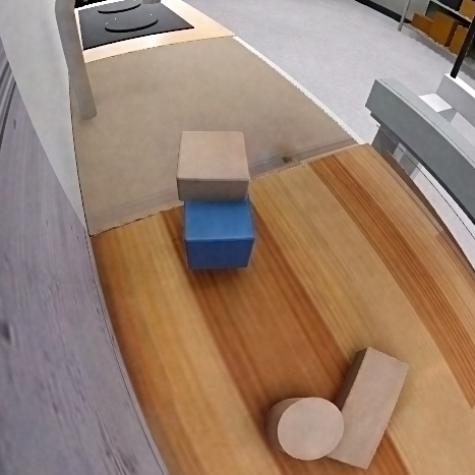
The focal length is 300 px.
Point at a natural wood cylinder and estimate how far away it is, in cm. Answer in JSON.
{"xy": [291, 423], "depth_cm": 9.2}
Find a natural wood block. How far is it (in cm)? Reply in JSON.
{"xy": [218, 165], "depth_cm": 11.7}
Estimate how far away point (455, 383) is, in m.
0.117
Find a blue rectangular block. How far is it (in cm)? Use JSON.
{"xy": [231, 243], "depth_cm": 11.6}
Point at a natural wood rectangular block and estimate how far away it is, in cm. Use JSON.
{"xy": [380, 382], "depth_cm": 11.2}
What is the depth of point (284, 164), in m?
0.221
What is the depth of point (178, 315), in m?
0.147
